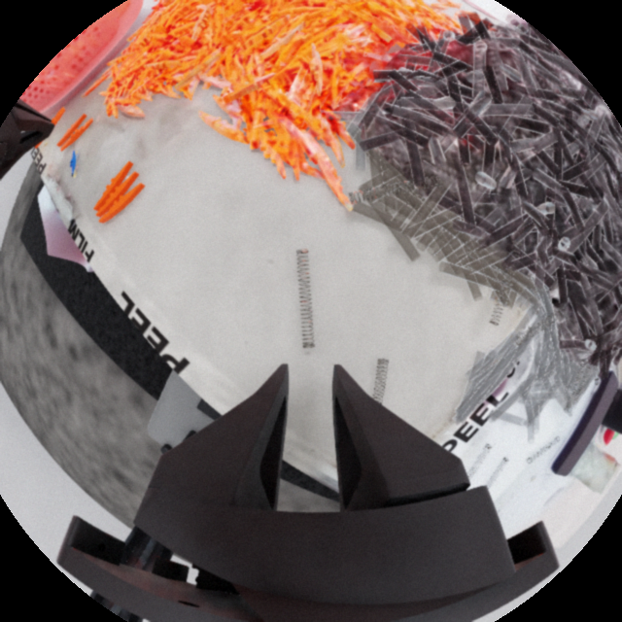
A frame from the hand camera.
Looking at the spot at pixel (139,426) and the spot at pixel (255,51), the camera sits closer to the spot at pixel (255,51).
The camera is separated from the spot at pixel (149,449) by 0.933 meters.
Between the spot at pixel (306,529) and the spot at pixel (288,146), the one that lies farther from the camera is the spot at pixel (288,146).
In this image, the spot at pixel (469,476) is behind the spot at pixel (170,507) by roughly 0.128 meters.
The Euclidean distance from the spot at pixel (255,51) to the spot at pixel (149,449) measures 1.443 meters.
